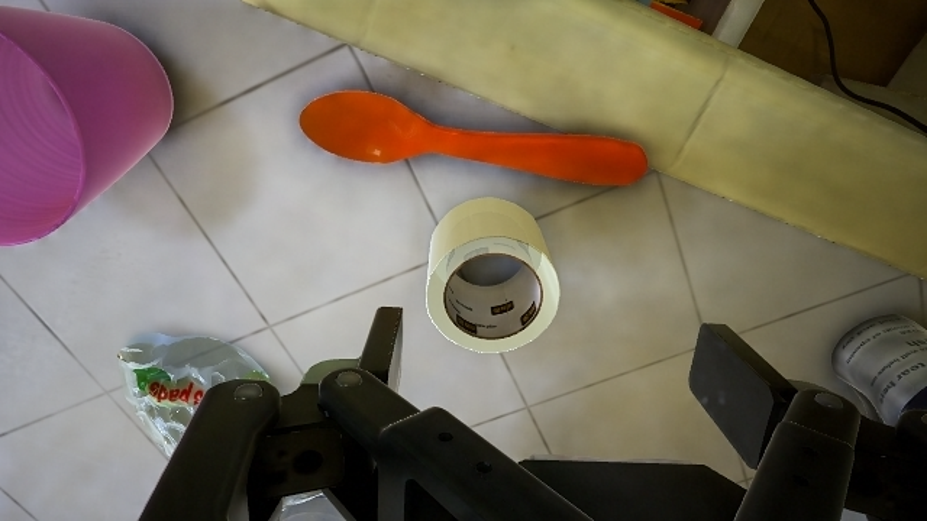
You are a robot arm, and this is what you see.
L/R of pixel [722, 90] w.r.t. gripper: right
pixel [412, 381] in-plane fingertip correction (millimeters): left by 51 and down by 94
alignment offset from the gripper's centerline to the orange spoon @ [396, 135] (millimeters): left by 52 and up by 47
